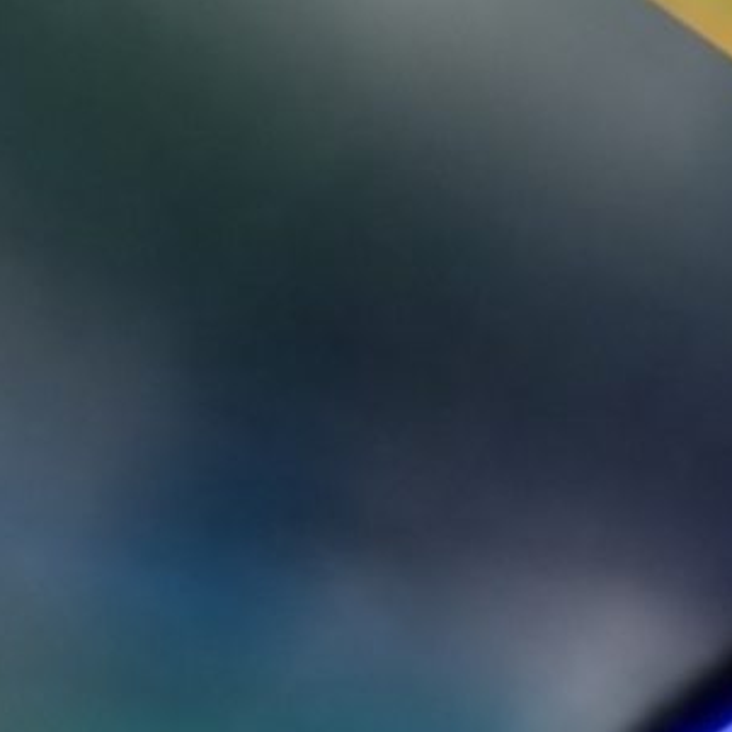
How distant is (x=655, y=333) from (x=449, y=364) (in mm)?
36

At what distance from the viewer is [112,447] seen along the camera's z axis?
144 mm

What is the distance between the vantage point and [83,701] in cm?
19.1

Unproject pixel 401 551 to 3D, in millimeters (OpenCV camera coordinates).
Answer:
(7, 39, 164)

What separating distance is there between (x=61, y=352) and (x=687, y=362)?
11.0 cm

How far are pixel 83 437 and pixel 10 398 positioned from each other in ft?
0.05

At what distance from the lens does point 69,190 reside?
115 mm

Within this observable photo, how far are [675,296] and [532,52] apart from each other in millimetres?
50

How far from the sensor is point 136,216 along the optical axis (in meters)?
0.12

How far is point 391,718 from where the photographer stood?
20.1cm

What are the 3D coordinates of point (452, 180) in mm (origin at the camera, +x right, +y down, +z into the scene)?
(13, -29, 116)

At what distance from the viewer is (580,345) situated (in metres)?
0.14

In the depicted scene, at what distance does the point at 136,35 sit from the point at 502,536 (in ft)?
0.38

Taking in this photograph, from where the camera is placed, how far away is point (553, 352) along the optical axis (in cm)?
13.5

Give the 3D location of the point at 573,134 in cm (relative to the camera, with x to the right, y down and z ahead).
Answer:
(3.1, -3.5, 11.2)

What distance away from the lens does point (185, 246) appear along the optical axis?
12.1 cm

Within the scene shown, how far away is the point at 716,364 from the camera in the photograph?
0.14 m
